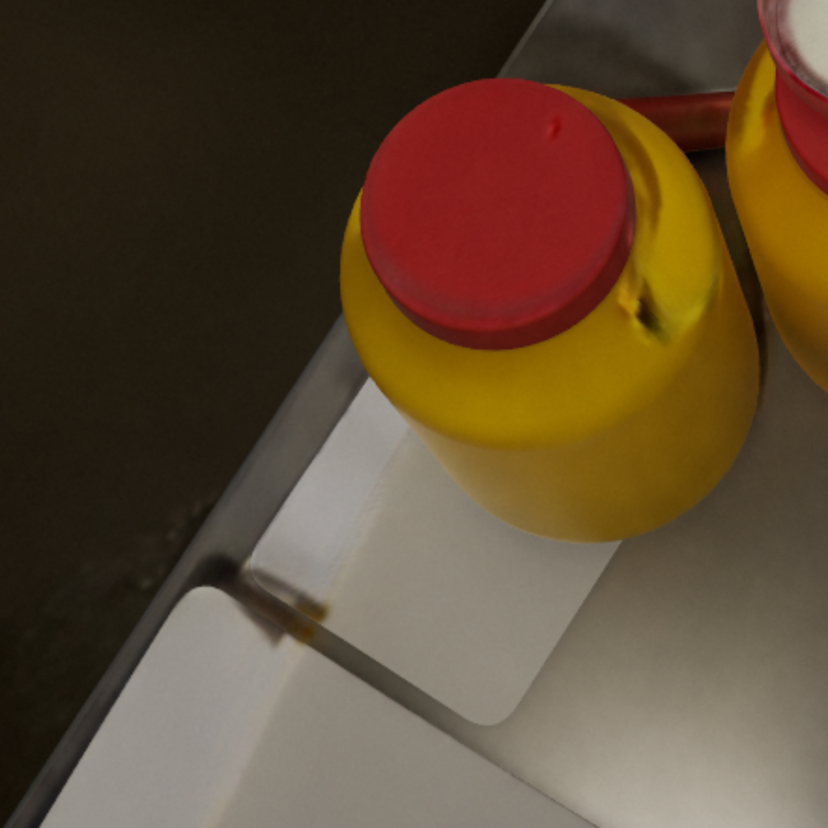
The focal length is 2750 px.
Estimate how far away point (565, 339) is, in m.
1.047
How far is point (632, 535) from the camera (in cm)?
120.3
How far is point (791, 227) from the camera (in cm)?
105.9
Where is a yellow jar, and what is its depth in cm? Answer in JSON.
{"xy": [686, 410], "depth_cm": 111.0}
